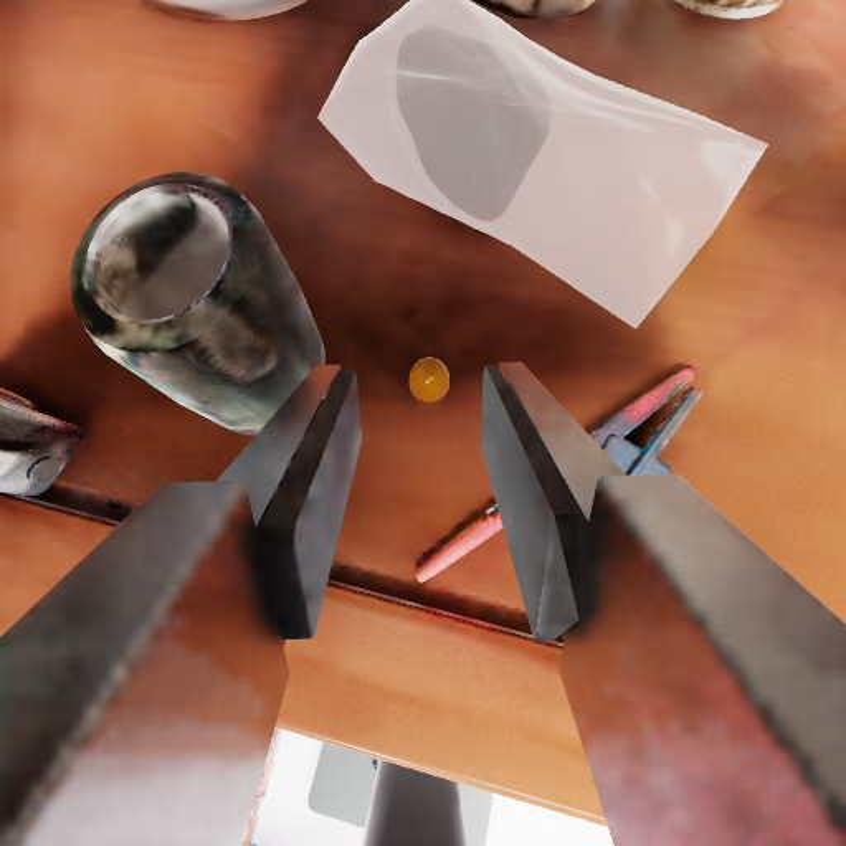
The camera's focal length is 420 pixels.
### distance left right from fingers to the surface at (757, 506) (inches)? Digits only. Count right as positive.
3.4

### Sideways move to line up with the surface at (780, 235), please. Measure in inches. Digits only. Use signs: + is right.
4.4

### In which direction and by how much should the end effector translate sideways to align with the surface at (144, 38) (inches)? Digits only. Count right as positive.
-4.0

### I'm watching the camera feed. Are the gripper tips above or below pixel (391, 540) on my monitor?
above

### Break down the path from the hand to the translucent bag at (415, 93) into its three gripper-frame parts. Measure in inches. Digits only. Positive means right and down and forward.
0.0, -2.4, 3.1

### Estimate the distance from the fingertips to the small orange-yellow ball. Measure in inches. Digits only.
1.1

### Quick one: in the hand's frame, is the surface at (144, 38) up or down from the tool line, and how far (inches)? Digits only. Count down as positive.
-3.5

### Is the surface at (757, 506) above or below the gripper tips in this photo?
below

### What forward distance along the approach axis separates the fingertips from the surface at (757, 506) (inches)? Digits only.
0.6

